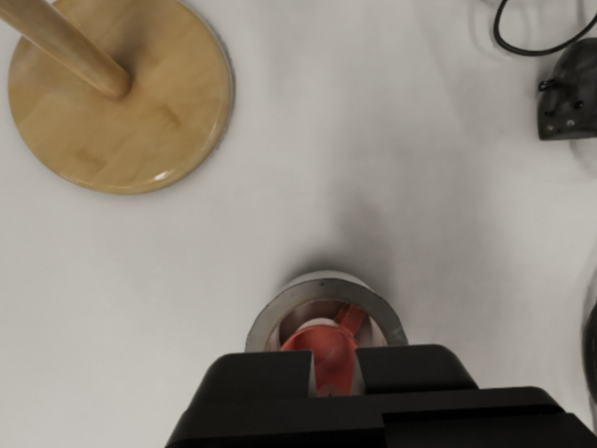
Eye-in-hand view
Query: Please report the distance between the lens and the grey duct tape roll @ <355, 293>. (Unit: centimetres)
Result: 14.3 cm
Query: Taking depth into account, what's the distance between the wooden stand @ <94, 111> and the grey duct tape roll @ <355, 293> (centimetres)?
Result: 23.3 cm
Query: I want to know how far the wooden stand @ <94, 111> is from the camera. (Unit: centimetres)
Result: 21.1 cm
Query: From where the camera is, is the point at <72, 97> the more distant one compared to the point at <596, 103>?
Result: Yes
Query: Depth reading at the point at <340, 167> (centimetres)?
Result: 20.2 cm
